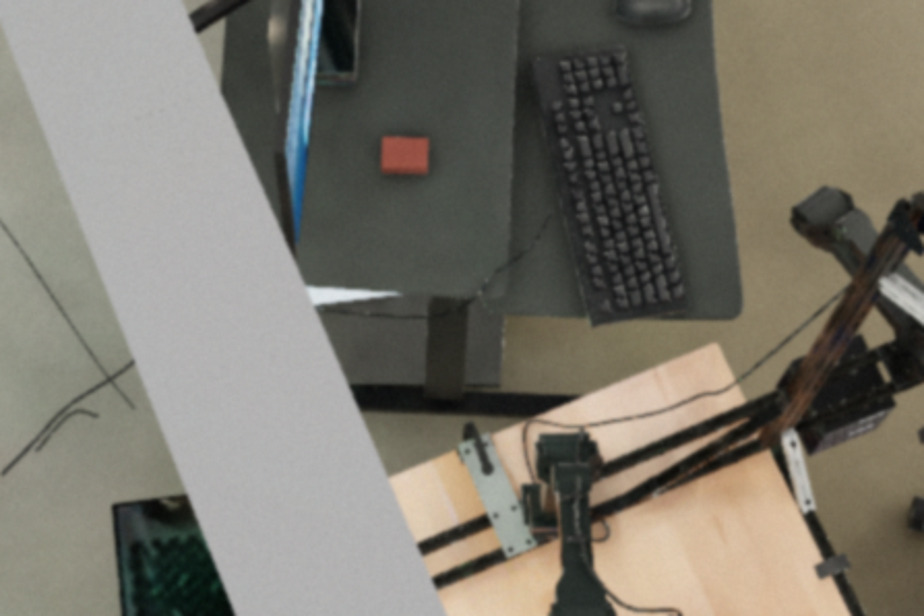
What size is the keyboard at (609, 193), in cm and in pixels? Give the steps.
True size: about 43.4 cm
Edges: (577, 54), (639, 318)
Size in pixels = sqrt((639 - 577)^2 + (318 - 54)^2) = 271 px
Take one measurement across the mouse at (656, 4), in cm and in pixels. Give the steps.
True size: about 12.1 cm
Edges: (613, 4), (690, 4)
Size in pixels = 690 - 613 = 77 px
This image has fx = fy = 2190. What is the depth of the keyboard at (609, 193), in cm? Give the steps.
Distance from the camera = focal length * true size / size in pixels = 2190 * 43.4 / 271 = 350.7 cm
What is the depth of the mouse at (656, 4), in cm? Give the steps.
Distance from the camera = focal length * true size / size in pixels = 2190 * 12.1 / 77 = 344.1 cm
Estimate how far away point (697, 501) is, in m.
3.293
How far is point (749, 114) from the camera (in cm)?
439.7
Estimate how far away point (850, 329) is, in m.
2.724
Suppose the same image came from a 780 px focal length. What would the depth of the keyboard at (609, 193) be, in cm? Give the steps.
Distance from the camera = focal length * true size / size in pixels = 780 * 43.4 / 271 = 124.9 cm
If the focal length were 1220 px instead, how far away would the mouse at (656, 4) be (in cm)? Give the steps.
Distance from the camera = focal length * true size / size in pixels = 1220 * 12.1 / 77 = 191.7 cm
